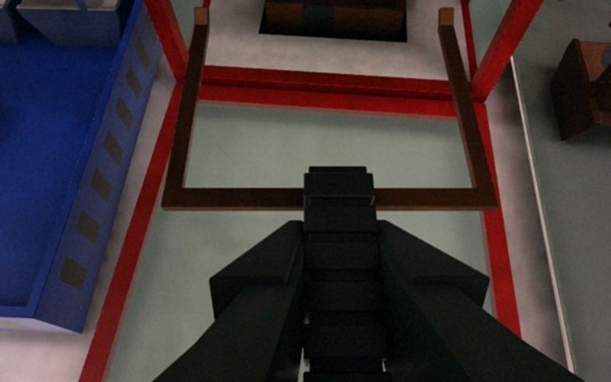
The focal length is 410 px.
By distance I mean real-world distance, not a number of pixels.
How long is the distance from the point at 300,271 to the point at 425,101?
160 mm

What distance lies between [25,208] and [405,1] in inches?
8.81

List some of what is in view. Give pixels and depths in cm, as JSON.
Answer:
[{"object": "black utensil", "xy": [352, 325], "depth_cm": 6.9}]

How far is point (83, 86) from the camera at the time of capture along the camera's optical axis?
0.749 feet

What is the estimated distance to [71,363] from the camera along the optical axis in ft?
0.55

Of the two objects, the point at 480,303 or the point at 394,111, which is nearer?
the point at 480,303

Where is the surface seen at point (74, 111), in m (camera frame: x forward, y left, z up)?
(0.220, 0.124, 0.043)

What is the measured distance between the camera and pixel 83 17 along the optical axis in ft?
0.73

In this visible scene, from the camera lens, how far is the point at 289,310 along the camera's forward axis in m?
0.06

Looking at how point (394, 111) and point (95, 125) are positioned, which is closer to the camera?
point (95, 125)

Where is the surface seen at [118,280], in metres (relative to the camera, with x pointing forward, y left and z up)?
(0.160, 0.073, -0.035)

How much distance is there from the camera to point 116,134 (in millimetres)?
193

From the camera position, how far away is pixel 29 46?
24.3cm

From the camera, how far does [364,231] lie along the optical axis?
3.04 inches

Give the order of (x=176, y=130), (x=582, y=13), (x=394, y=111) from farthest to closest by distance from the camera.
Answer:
(x=582, y=13)
(x=394, y=111)
(x=176, y=130)

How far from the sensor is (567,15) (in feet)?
0.84

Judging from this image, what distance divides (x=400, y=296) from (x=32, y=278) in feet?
0.58

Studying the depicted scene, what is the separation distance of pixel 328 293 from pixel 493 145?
0.18m
